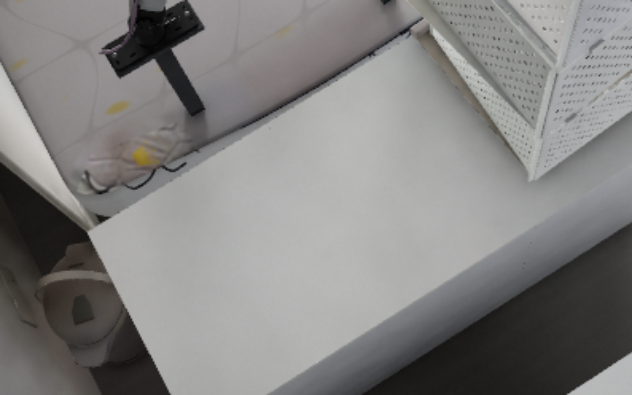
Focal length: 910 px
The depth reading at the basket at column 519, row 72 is 140 centimeters.
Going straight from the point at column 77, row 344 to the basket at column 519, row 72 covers 134 centimeters.
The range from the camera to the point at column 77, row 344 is 223 centimeters.
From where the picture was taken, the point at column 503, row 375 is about 235 centimeters away.
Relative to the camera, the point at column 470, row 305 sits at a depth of 217 centimeters.
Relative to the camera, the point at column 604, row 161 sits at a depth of 178 centimeters.
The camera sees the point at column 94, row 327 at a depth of 222 centimeters.
